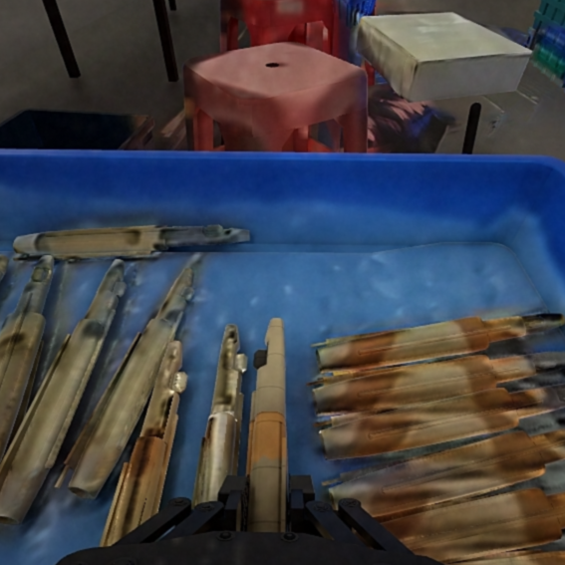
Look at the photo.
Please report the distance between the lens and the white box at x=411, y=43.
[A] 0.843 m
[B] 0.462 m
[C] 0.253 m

A

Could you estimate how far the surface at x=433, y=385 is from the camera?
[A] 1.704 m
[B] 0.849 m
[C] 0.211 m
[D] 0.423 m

C

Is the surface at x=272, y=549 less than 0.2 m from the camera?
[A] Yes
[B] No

A

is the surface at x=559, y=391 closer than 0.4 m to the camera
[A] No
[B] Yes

B

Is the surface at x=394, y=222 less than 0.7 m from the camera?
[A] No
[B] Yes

B

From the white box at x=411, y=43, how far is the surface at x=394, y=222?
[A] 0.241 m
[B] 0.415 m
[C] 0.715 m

C

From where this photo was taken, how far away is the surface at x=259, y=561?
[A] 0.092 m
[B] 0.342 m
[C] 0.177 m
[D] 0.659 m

A

